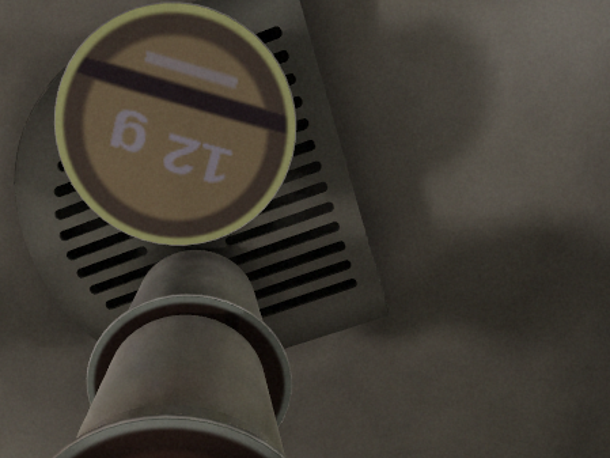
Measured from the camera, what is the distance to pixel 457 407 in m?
0.240

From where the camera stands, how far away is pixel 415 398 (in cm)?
23.6

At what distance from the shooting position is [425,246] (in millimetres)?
215

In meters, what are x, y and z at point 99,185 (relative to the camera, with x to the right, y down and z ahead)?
(-0.043, -0.009, 0.114)

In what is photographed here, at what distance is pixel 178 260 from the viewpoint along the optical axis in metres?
0.160

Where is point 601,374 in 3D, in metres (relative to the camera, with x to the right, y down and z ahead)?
(0.111, 0.057, 0.244)

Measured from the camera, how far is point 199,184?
11.7 centimetres

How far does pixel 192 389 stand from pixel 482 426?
18.1 cm

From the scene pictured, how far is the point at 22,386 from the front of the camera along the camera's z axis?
8.25 inches

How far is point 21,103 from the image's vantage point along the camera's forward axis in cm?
17.8

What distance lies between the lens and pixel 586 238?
0.734 feet

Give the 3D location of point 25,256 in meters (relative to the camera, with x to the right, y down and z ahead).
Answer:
(-0.102, 0.010, 0.194)

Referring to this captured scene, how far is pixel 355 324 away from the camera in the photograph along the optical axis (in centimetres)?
18.5
